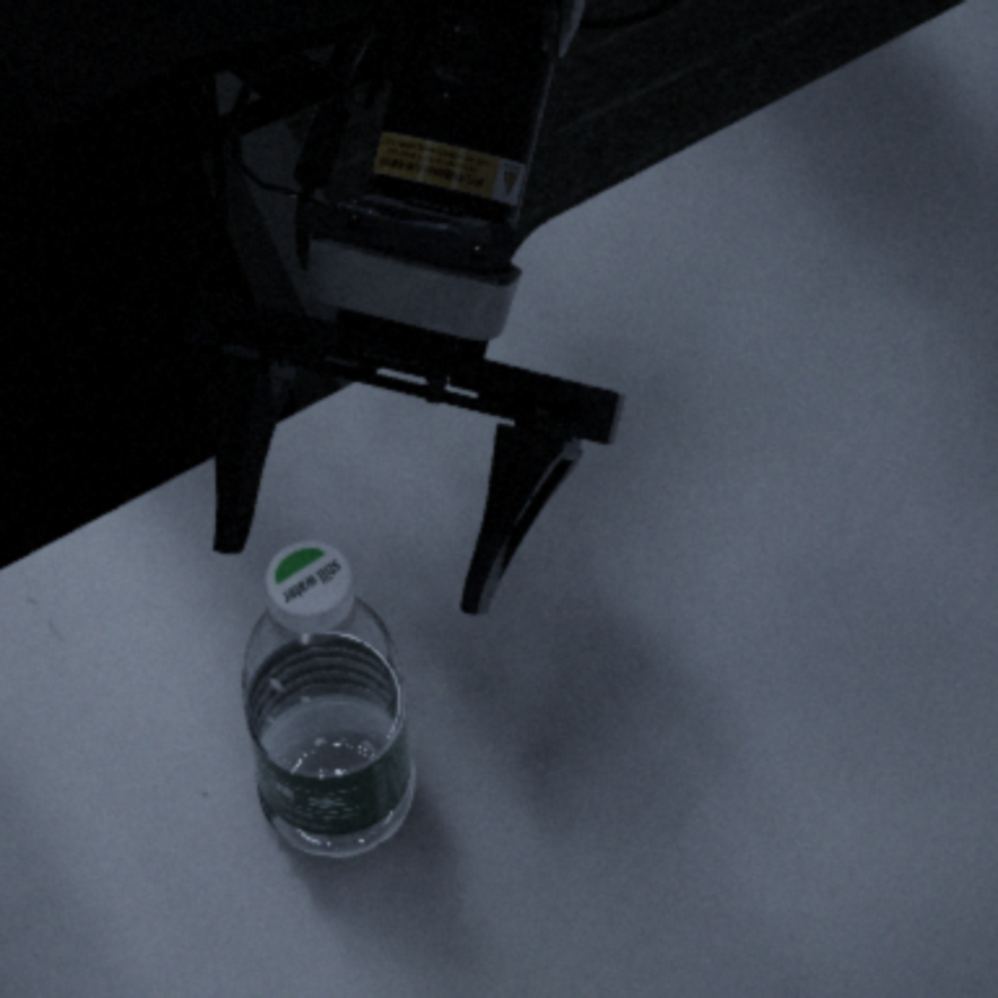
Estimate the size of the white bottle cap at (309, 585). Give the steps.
True span ≈ 3.3 cm
Endpoints: (309, 540), (309, 633)
Apparent span = 633 - 540 = 93 px
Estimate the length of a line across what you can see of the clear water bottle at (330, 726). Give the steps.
True span ≈ 5.9 cm
Endpoints: (249, 738), (407, 715)
Apparent span = √((407 - 249)² + (738 - 715)²) = 160 px
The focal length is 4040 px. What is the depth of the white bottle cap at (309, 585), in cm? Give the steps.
Depth = focal length × true span / apparent span = 4040 × 3.3 / 93 = 143.4 cm
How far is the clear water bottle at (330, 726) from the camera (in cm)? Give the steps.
Depth = focal length × true span / apparent span = 4040 × 5.9 / 160 = 149.0 cm
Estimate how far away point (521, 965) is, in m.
1.536
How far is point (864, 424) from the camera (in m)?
1.643
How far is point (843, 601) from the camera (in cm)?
160.4
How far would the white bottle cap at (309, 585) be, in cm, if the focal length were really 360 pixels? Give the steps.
Depth = focal length × true span / apparent span = 360 × 3.3 / 93 = 12.8 cm
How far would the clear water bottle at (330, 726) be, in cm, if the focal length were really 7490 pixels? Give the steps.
Depth = focal length × true span / apparent span = 7490 × 5.9 / 160 = 276.2 cm
